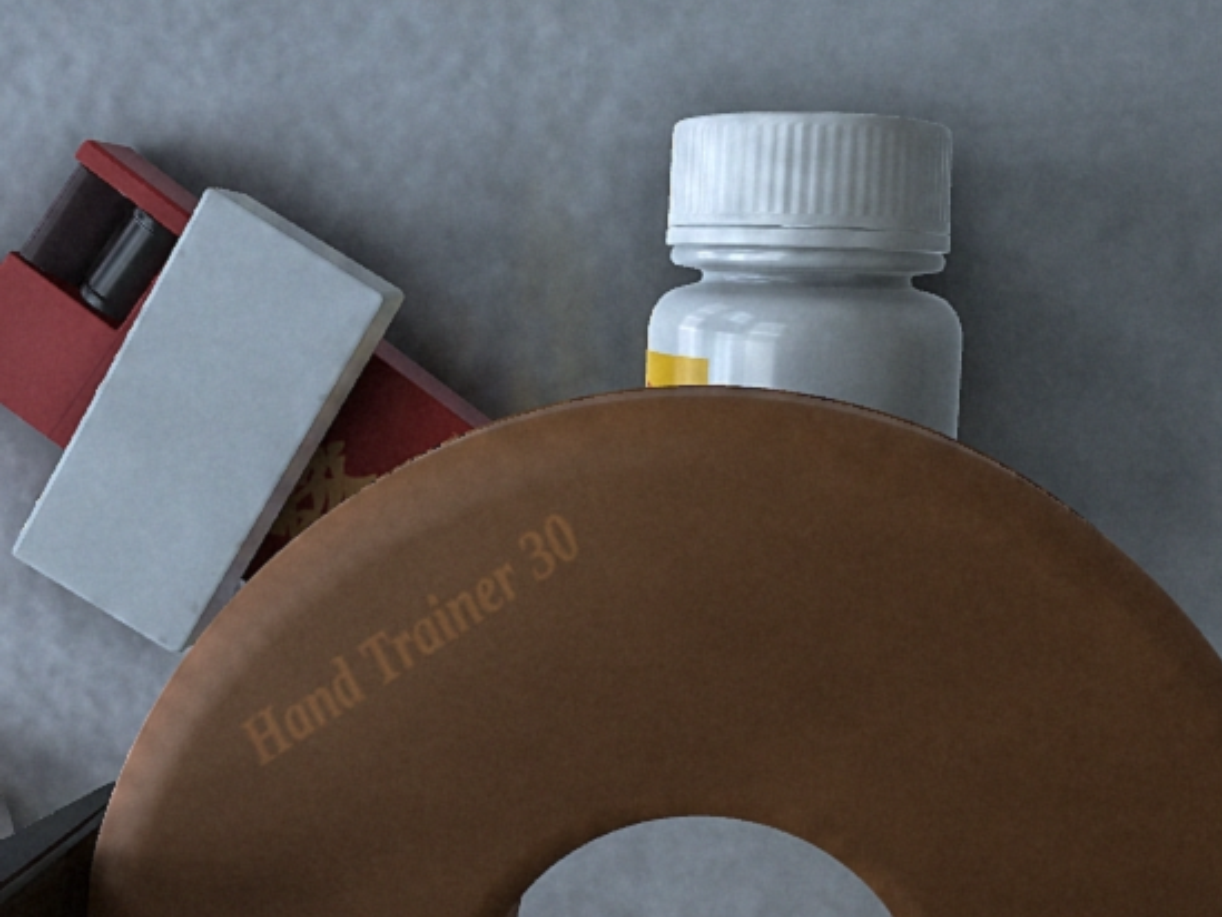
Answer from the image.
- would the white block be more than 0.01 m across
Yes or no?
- Yes
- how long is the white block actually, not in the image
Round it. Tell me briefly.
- Around 0.05 m long.
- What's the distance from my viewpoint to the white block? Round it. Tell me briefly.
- The camera is 0.15 m from the white block.
